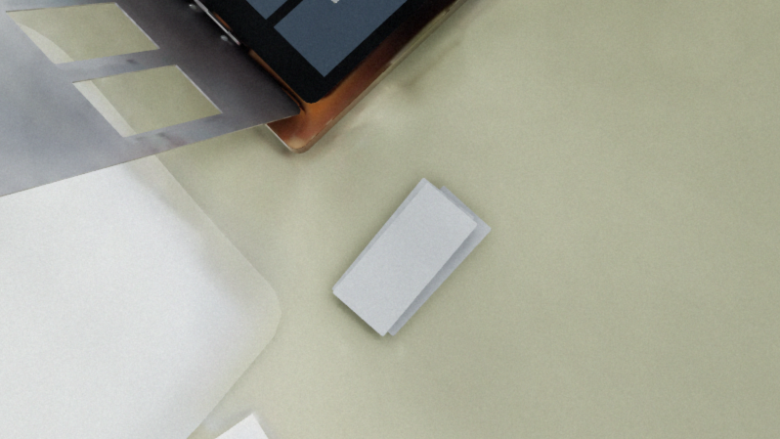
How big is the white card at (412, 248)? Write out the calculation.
Actual size ≈ 7.5 cm
Edges: (357, 314), (452, 202)
Size in pixels = sqrt((452 - 357)^2 + (314 - 202)^2) = 147 px
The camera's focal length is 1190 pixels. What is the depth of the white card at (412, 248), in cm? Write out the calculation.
Depth = focal length * actual size / size in pixels = 1190 * 7.5 / 147 = 60.7 cm
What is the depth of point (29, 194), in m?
0.62
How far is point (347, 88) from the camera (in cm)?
62.8
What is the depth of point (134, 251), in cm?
61.1
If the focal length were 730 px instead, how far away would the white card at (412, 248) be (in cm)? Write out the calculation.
Depth = focal length * actual size / size in pixels = 730 * 7.5 / 147 = 37.2 cm
